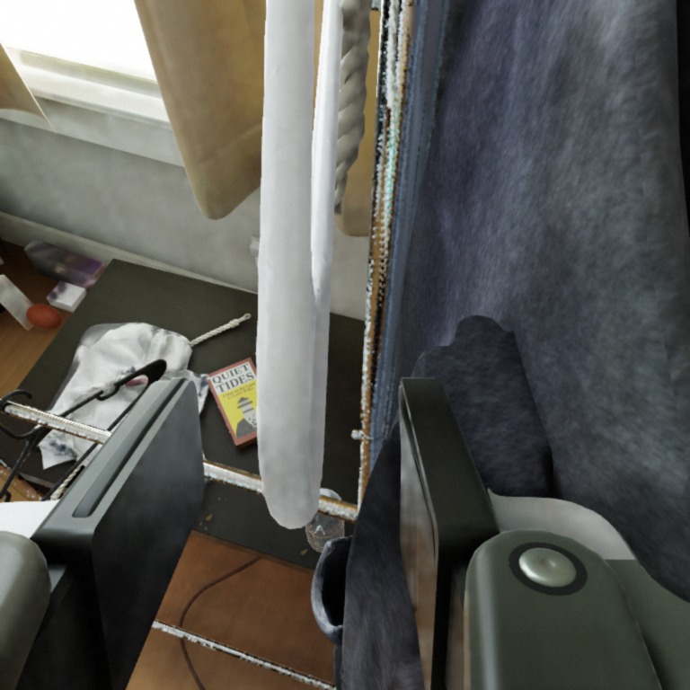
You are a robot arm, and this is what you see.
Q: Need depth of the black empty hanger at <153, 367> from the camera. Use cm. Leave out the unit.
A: 96.8
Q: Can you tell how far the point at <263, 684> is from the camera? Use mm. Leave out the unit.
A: 1320
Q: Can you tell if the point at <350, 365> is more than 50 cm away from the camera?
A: Yes
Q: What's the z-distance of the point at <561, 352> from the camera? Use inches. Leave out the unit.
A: 3.2
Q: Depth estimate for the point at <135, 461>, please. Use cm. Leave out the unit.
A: 6.4
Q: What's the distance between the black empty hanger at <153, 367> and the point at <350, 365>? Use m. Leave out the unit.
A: 0.451
